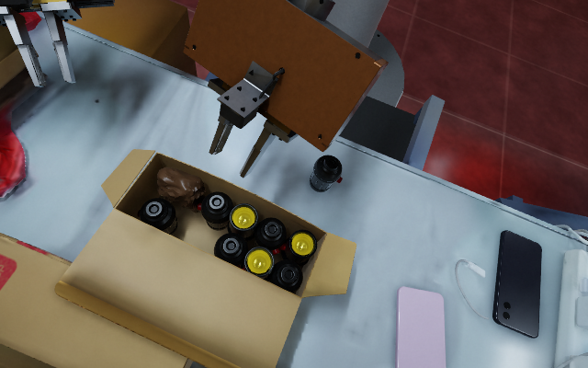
Question: So how far is the brown packing paper at (186, 190) from the smartphone at (429, 350) in metres? Roughly is fine. Reply in plain English.
Answer: The direct distance between the brown packing paper at (186, 190) and the smartphone at (429, 350) works out to 0.36 m.

Question: So how far is the point at (219, 88) from the small black cylinder at (327, 175) in metres? Roughly is fine. Reply in plain English.
Answer: The direct distance between the point at (219, 88) and the small black cylinder at (327, 175) works out to 0.20 m.

Question: So how far is the point at (171, 16) from the packed cylinder at (247, 222) in metres? Roughly is fine. Reply in plain English.
Answer: The direct distance between the point at (171, 16) and the packed cylinder at (247, 222) works out to 0.75 m.

Question: So how far is the dark phone at (507, 305) from the point at (528, 311) in metres? Roughly is fine. Reply in plain English.
Answer: The direct distance between the dark phone at (507, 305) and the point at (528, 311) works out to 0.03 m.

Question: So how far is the point at (285, 218) from the point at (327, 271) in metres? Roughly is fine. Reply in plain English.
Answer: The direct distance between the point at (285, 218) and the point at (327, 271) works out to 0.09 m.

Question: So how far is the point at (93, 246) from the point at (20, 11) in metres? Roughly is fine. Reply in plain English.
Answer: The direct distance between the point at (93, 246) and the point at (20, 11) works out to 0.26 m.

Question: The point at (20, 11): more than 0.1 m from the lens or not? Reply YES or NO.
Answer: YES.

